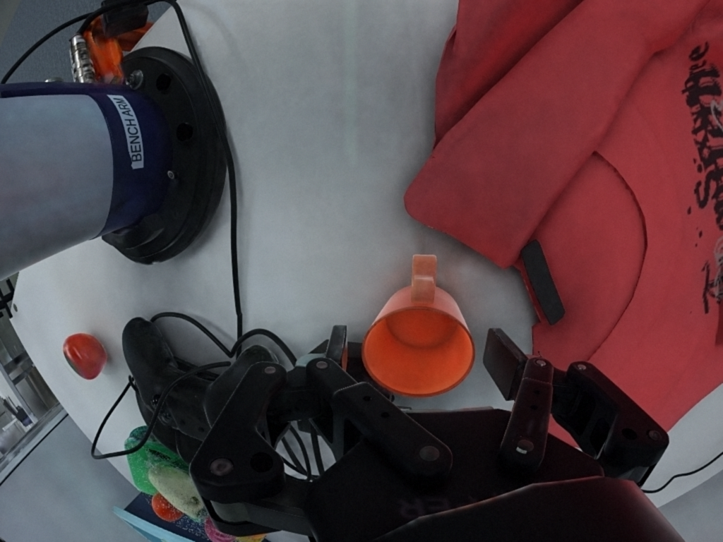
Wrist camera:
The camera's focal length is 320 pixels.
Input: What is the distance between the red toy tomato at <88, 363> and the orange toy cup at <416, 358>, measured point to point?
[A] 25.0 cm [B] 12.0 cm [C] 17.3 cm [D] 36.1 cm
Output: [D]
Input: What is the distance between pixel <640, 164> and pixel <672, 255>, measured point to point?
[A] 30.2 cm [B] 6.5 cm [C] 14.0 cm [D] 65.3 cm
Output: [B]
Input: What is the distance between pixel <283, 166> and pixel <692, 404>, measured point to point?
[A] 37.8 cm [B] 12.6 cm [C] 21.8 cm [D] 7.2 cm
Output: [A]
Input: What is the distance between pixel <619, 126> and pixel <600, 377>, measured point to point?
[A] 12.6 cm [B] 6.7 cm
Output: [A]
Input: Between the orange toy cup at <416, 358> and the red toy tomato at <88, 363>, how much farther out is the latter?
[A] 3.5 cm [B] 7.4 cm
Output: [B]
Input: Which lies at the greater depth: pixel <283, 166> or pixel <600, 377>?
[A] pixel <600, 377> [B] pixel <283, 166>
Output: [B]
Input: What's the depth of pixel <640, 164> in this frame?
[A] 3.0 cm [B] 24.9 cm [C] 12.3 cm [D] 6.0 cm
Output: [C]
